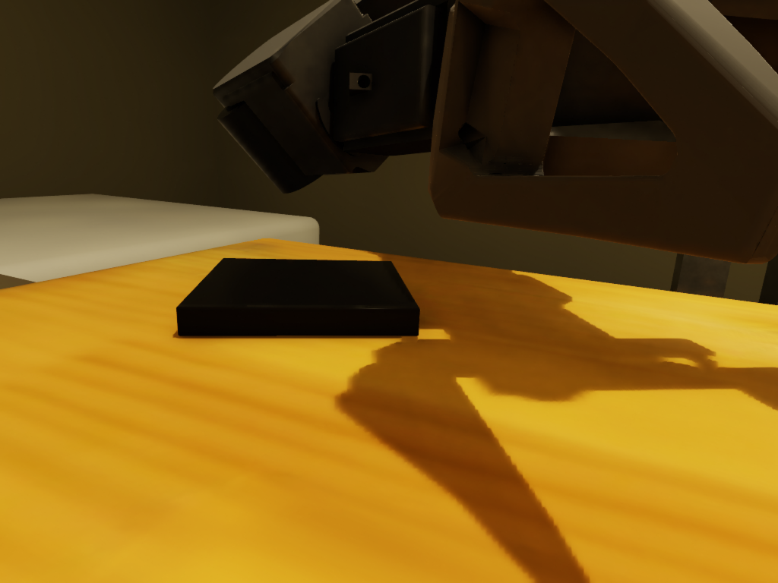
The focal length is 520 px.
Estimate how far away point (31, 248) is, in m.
1.402
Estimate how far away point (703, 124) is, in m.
0.061
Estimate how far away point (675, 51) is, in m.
0.064
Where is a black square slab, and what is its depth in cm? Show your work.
Position in the image: (275, 287)
Edge pixels: (186, 297), (413, 297)
Apparent size = 413 - 186 = 227 px
Actual size: about 7.8 cm
Depth = focal length * actual size / apparent size = 520 * 7.8 / 227 = 17.9 cm
